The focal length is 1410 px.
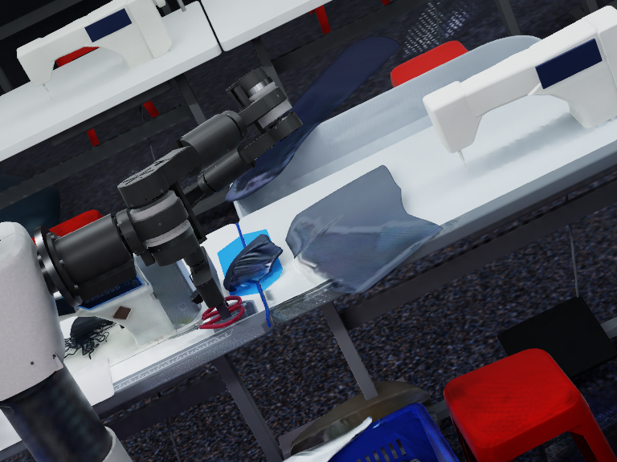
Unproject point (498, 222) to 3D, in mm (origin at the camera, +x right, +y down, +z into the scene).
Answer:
(462, -21, 3420)

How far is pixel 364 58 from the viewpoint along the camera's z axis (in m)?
4.25

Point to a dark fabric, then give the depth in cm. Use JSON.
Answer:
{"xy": [238, 275], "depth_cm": 342.8}

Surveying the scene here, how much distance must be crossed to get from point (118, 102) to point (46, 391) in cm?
217.6

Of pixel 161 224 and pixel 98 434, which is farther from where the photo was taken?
pixel 98 434

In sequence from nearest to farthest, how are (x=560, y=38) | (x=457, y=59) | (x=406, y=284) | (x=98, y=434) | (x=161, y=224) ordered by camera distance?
(x=161, y=224), (x=98, y=434), (x=560, y=38), (x=406, y=284), (x=457, y=59)

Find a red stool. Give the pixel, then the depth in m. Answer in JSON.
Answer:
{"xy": [513, 401], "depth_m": 3.170}

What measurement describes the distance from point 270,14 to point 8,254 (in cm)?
237.3

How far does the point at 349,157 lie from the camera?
405.6cm

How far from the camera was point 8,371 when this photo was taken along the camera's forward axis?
2.77m

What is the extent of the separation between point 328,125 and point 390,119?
7.09 inches

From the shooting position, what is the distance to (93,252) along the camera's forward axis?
275.7 centimetres

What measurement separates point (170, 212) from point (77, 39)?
7.580 ft

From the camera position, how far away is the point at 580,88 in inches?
131.52

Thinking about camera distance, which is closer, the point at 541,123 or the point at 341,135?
the point at 541,123

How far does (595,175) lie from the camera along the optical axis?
11.208ft

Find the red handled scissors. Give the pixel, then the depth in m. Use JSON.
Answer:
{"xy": [212, 326], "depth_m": 3.282}

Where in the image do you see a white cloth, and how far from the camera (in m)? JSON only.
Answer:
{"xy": [315, 455], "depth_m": 3.383}

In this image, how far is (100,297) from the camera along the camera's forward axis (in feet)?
10.93

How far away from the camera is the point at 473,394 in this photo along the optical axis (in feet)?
10.65

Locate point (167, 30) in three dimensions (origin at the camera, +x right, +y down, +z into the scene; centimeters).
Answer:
(-50.2, -71.3, 500.4)
